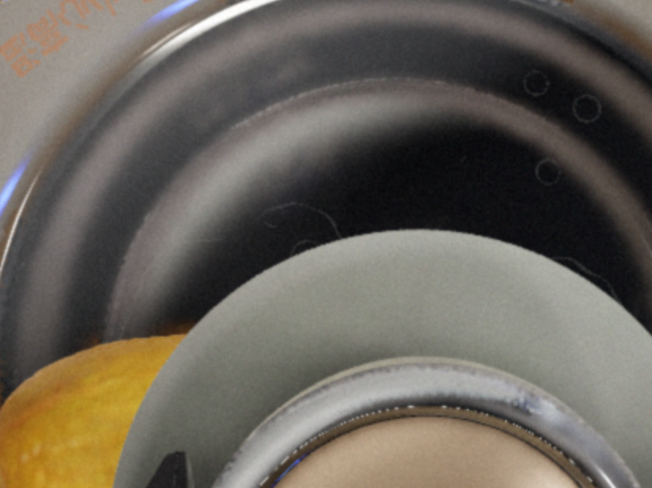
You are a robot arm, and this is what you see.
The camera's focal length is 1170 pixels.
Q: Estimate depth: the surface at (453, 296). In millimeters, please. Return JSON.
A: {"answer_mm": 132}
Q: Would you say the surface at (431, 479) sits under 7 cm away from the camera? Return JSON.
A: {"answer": false}
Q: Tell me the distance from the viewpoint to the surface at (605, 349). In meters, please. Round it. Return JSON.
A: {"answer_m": 0.13}
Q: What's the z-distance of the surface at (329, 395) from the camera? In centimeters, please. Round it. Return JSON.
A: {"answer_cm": 11}
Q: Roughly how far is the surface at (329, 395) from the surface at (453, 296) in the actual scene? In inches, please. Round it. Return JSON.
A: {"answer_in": 1}
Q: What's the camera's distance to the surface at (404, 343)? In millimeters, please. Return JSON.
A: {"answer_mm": 131}
